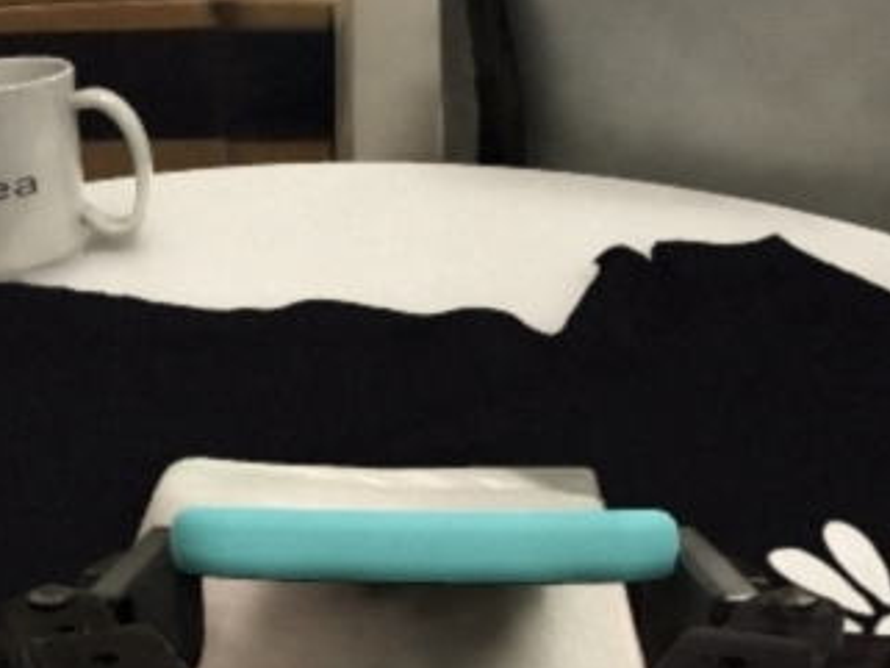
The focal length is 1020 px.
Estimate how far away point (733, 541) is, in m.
0.301
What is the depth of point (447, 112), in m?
0.776
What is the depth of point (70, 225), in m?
0.499
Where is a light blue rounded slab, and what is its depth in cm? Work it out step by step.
Location: (555, 544)
Edge pixels: (172, 544), (679, 548)
Size in the image = sqrt((679 - 172)^2 + (548 - 544)^2) = 507 px
Physical size ≈ 6.7 cm
Distance = focal length * physical size / size in the image = 1020 * 6.7 / 507 = 13.5 cm
